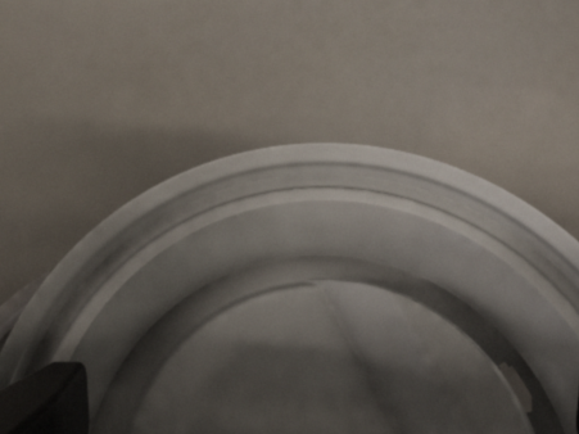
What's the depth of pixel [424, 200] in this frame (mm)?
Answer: 127
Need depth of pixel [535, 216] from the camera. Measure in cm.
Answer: 12.0
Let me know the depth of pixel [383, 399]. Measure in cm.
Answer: 12.3
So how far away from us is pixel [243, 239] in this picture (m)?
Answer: 0.129
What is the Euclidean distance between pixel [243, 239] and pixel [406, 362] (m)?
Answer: 0.031
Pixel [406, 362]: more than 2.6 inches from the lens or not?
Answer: yes
